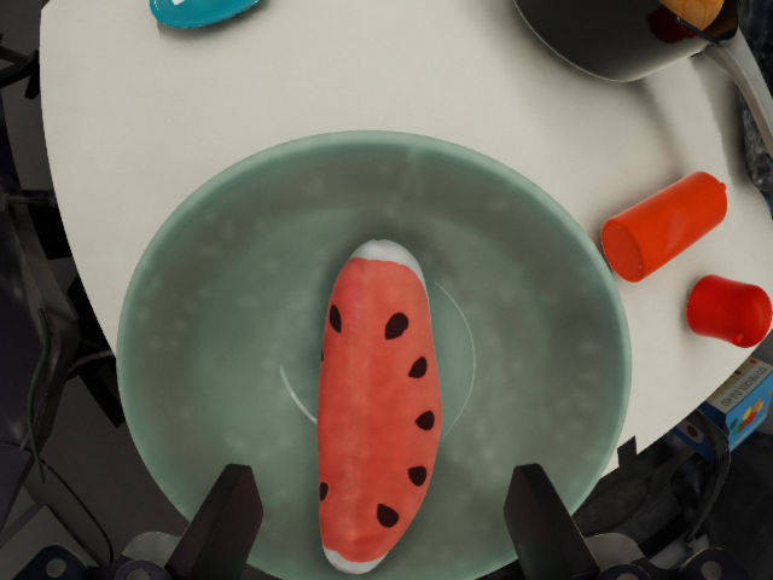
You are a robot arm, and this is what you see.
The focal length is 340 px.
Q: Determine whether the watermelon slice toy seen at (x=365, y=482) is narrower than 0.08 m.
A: Yes.
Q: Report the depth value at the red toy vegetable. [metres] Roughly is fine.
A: About 0.14 m.
